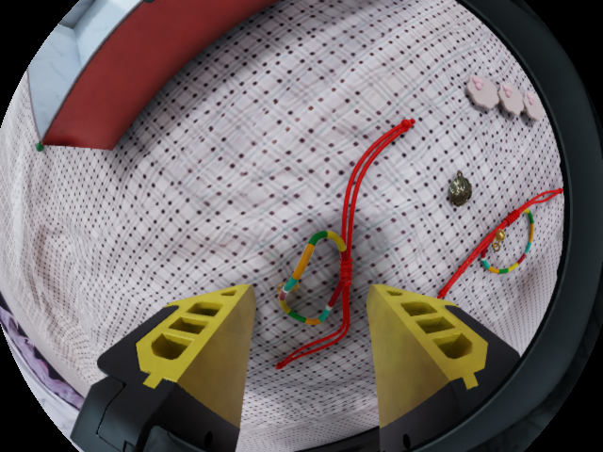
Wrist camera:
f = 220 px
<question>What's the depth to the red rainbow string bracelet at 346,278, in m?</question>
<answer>0.092</answer>
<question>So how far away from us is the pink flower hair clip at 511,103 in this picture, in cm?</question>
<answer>6.4</answer>
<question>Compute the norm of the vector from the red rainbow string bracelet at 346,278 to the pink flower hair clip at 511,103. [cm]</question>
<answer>13.1</answer>
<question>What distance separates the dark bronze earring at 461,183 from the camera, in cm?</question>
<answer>8.1</answer>
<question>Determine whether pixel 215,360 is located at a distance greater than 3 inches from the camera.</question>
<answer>No</answer>
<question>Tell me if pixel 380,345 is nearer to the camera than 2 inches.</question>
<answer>No</answer>
